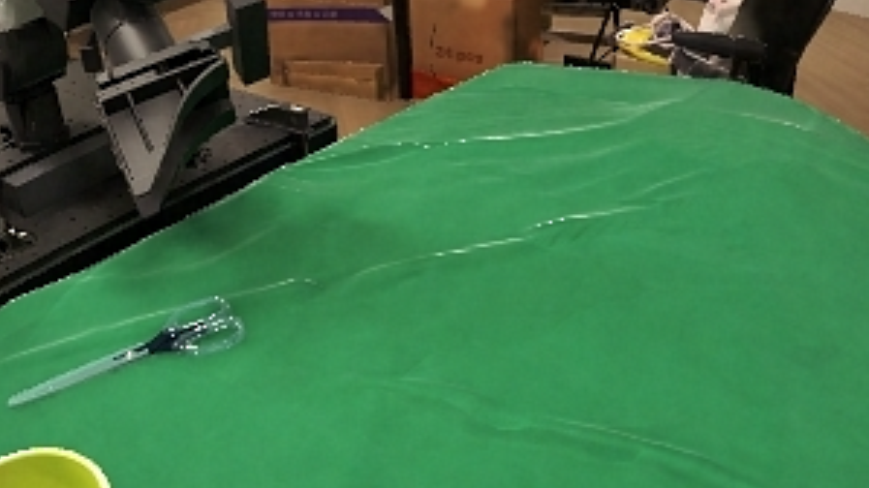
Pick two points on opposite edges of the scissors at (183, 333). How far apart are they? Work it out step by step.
Real span ≈ 9.0 cm
Edges: (122, 354), (236, 316)
Span in the image = √((236 − 122)² + (354 − 316)²) = 120 px
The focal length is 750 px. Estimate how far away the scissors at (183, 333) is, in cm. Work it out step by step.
Distance = focal length × real span / span in the image = 750 × 9.0 / 120 = 56.2 cm
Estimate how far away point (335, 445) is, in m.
0.448
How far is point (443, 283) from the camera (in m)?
0.586
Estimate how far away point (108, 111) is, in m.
0.519
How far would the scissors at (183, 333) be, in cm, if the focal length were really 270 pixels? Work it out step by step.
Distance = focal length × real span / span in the image = 270 × 9.0 / 120 = 20.2 cm
